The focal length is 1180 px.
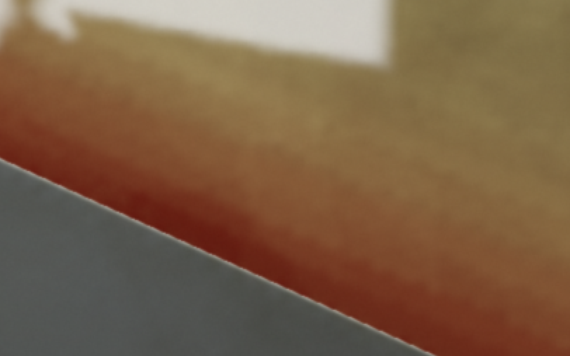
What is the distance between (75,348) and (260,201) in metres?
0.042

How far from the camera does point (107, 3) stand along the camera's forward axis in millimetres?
139

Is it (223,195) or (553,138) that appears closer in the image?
(553,138)

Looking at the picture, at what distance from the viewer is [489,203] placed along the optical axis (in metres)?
0.137

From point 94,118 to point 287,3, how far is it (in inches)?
1.72

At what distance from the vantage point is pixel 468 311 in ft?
0.511

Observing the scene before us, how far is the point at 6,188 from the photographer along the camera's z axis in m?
0.133

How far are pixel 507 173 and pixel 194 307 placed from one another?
3.8 cm

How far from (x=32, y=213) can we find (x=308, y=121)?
3.4 cm

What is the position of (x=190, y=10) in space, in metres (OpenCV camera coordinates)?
(-0.011, -0.019, 0.134)

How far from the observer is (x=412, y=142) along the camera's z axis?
0.134 m

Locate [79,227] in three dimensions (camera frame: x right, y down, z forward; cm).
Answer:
(-2.3, 0.6, 13.0)

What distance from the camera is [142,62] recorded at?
0.145 m

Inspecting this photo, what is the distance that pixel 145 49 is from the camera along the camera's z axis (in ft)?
0.469

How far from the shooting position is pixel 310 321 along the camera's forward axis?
0.124 metres

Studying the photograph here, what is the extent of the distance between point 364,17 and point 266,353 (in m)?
0.036

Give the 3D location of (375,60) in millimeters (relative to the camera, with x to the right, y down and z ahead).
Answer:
(10, -13, 127)

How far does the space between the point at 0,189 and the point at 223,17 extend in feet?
0.104

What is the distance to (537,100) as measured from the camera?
0.121m

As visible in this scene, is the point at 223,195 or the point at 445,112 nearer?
the point at 445,112
